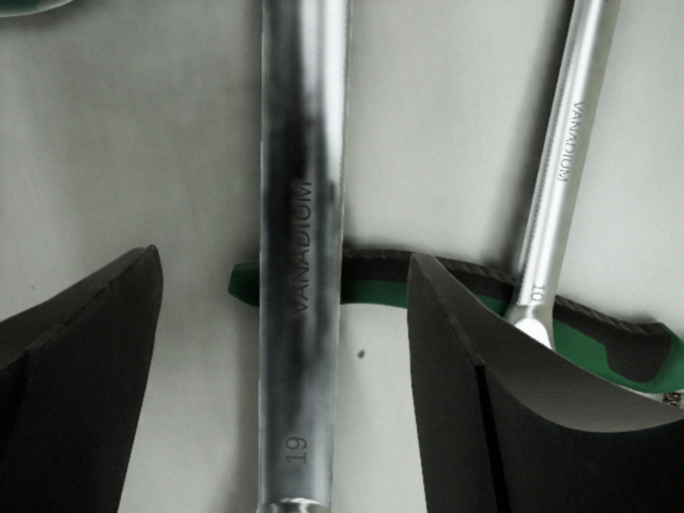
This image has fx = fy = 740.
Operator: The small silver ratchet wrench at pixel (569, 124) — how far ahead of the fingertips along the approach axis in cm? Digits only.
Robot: 3.9
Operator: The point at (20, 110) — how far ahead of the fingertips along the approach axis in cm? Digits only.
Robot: 5.0
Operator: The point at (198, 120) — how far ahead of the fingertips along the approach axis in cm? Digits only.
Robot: 4.9
